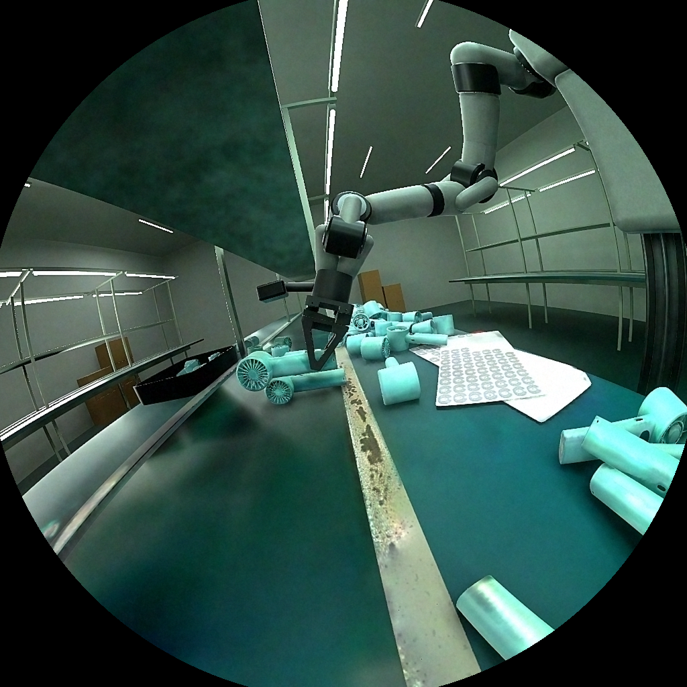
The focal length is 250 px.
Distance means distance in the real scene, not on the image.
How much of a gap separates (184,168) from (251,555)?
0.531 metres

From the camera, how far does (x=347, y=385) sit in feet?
1.484

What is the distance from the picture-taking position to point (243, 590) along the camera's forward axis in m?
0.099

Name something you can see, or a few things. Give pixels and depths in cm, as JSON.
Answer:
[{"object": "handheld fan", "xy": [298, 364], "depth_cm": 35.7}, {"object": "beige worn rail", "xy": [421, 599], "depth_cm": 8.2}, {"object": "white sticker sheet", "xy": [484, 373], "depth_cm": 34.8}, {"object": "mint green fan", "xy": [371, 344], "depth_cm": 54.9}]

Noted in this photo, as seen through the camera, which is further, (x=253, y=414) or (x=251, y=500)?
(x=253, y=414)

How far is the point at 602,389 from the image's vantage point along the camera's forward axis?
0.190m

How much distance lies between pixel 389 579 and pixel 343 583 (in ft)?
0.101

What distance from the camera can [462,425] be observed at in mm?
251

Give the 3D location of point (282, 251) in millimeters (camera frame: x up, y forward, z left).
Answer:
(494, 1234, 331)

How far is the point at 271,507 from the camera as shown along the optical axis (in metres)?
0.189

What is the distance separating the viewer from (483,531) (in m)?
0.117

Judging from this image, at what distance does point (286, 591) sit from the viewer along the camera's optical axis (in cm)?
10.2

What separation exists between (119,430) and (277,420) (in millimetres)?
476

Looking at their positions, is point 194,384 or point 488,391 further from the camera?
point 194,384

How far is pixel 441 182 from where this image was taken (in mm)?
358

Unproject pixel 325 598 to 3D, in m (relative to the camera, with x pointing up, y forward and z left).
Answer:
(-0.162, 0.095, 0.012)

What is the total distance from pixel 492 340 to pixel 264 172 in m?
0.613

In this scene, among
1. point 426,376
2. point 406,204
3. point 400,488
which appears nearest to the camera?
point 400,488
